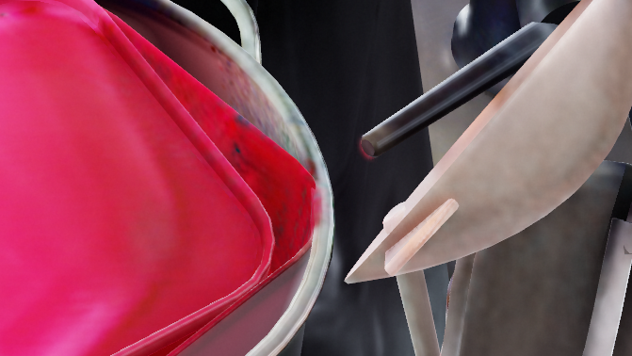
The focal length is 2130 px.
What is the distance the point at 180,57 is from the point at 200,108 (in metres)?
0.036

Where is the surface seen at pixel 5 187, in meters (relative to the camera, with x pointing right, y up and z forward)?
(-0.101, -0.003, 0.690)

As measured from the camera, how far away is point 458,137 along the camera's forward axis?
73.2cm

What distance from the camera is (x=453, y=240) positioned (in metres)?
0.504

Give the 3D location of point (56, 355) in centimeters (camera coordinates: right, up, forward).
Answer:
(-8.0, -5.5, 65.6)

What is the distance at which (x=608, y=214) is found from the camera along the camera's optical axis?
1.898 feet

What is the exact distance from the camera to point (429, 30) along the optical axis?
0.771 metres

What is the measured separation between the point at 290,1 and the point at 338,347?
0.214 m

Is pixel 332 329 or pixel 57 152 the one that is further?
pixel 332 329

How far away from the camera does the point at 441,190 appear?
0.487 meters

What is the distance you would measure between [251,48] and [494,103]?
0.683ft

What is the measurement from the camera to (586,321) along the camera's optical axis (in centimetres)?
59.7

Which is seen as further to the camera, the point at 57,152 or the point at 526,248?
the point at 57,152

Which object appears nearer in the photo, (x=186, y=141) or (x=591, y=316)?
(x=591, y=316)

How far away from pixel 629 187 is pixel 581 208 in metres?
0.014

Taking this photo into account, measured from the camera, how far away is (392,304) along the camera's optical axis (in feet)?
2.529

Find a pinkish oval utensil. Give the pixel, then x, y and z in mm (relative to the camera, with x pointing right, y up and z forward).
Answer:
[525, 148], at (49, 7, 493)

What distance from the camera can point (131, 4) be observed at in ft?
2.480
